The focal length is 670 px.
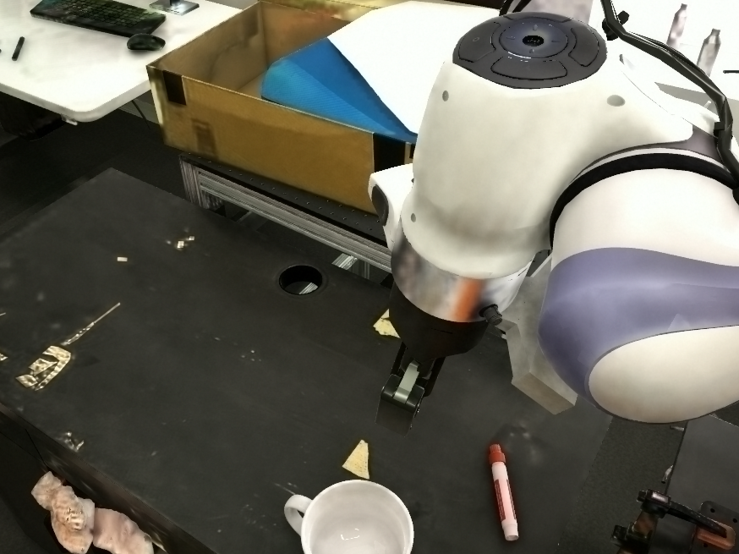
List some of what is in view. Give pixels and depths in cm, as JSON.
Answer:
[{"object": "bottle", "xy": [708, 44], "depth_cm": 167.6}, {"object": "keyboard", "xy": [88, 11], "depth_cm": 192.2}, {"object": "white green mug", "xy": [355, 535], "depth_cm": 79.5}, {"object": "red white marker", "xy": [502, 493], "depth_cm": 83.0}]

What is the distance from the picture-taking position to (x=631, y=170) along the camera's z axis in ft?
1.081

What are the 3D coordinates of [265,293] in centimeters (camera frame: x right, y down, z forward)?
(-17.0, 2.6, 110.4)

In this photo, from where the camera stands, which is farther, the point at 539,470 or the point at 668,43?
the point at 668,43

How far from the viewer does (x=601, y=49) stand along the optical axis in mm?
320

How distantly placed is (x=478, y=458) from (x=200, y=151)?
73.7cm

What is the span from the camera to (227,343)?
3.350 feet

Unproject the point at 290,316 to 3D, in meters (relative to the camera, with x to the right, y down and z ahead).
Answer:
(-0.125, 0.063, 1.066)

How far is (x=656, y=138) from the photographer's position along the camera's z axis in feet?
1.096

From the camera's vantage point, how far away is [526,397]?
0.960 meters

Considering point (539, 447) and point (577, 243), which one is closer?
point (577, 243)

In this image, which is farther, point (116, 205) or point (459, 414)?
point (116, 205)

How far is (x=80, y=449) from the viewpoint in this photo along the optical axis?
880 mm

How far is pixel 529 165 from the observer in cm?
33.0

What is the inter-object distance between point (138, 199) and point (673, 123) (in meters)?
1.123

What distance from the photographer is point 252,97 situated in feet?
3.566

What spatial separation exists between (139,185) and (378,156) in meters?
0.545

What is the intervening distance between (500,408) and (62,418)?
60.3 cm
